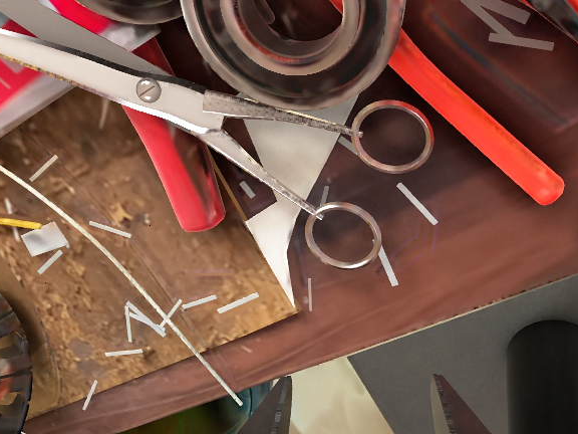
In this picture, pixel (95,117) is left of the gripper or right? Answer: Left, that's it.
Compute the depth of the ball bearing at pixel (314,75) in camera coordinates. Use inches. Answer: It's roughly 7 inches from the lens.
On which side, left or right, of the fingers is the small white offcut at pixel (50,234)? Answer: Left, no doubt.
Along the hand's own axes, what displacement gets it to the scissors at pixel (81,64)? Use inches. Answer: Travel 4 inches to the left, 3 inches up and 3 inches forward.
